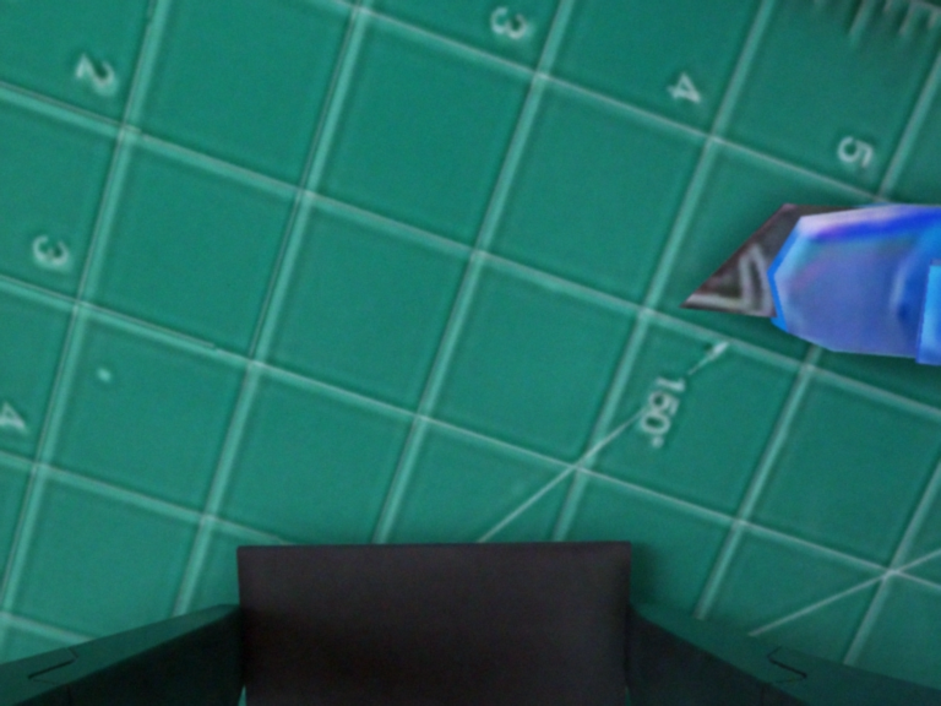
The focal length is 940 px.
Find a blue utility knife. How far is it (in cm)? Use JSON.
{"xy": [861, 262], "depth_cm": 12.3}
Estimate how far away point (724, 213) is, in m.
0.13
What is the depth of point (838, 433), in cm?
14.0
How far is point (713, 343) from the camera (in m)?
0.14
